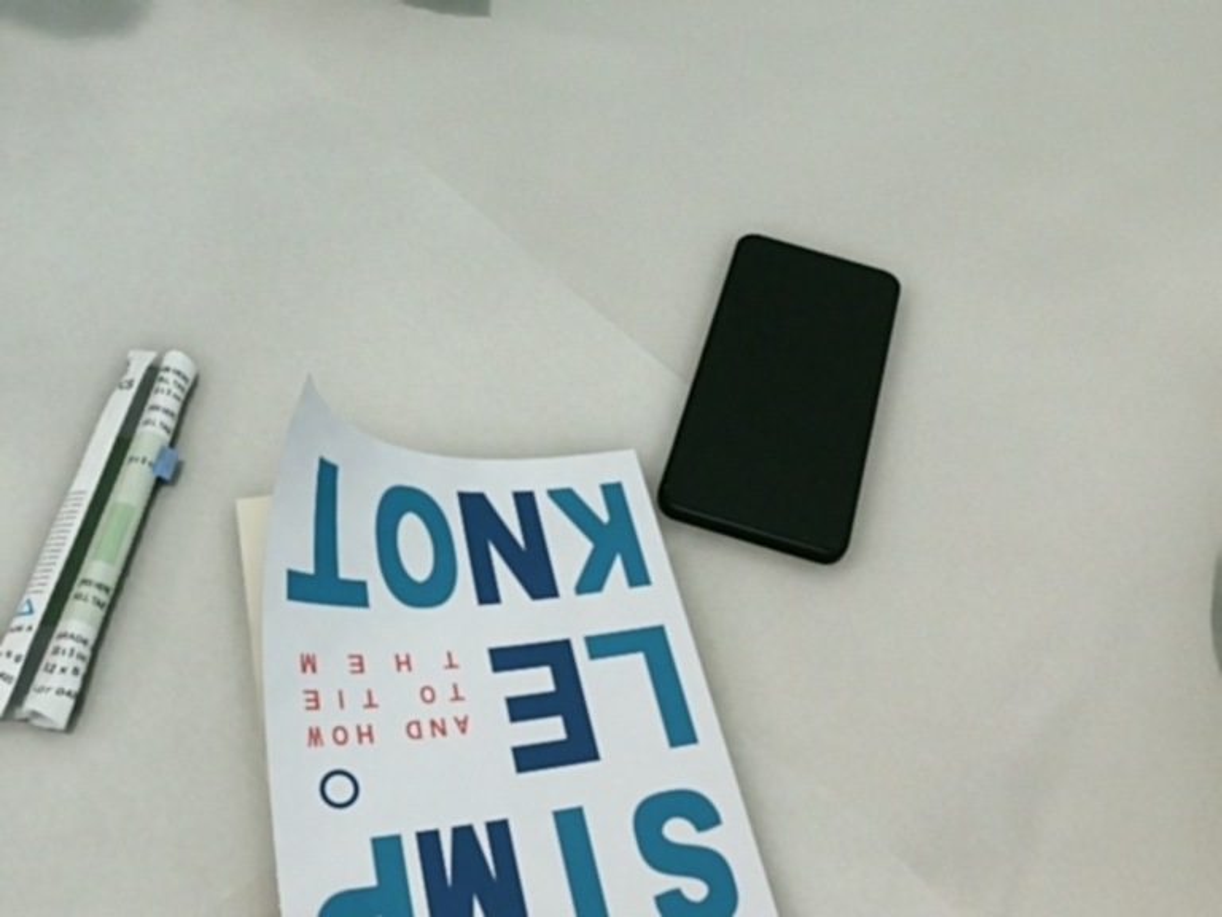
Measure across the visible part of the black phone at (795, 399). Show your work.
Real span: about 7.1 cm
Edge pixels: (695, 370), (873, 423)
Span in the image = sqrt((873 - 695)^2 + (423 - 370)^2) = 186 px
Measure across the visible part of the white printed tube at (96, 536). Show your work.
Real span: about 2.6 cm
Edge pixels: (57, 520), (128, 550)
Span in the image = sqrt((128 - 57)^2 + (550 - 520)^2) = 77 px
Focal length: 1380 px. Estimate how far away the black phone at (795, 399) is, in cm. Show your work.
Depth = focal length * real span / span in the image = 1380 * 7.1 / 186 = 52.7 cm
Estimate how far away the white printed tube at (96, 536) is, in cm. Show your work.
Depth = focal length * real span / span in the image = 1380 * 2.6 / 77 = 46.6 cm
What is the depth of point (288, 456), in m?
0.424
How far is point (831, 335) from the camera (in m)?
0.556
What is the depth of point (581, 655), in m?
0.448
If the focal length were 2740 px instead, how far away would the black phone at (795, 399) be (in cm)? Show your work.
Depth = focal length * real span / span in the image = 2740 * 7.1 / 186 = 104.6 cm
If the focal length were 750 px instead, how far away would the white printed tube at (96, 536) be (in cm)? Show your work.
Depth = focal length * real span / span in the image = 750 * 2.6 / 77 = 25.3 cm
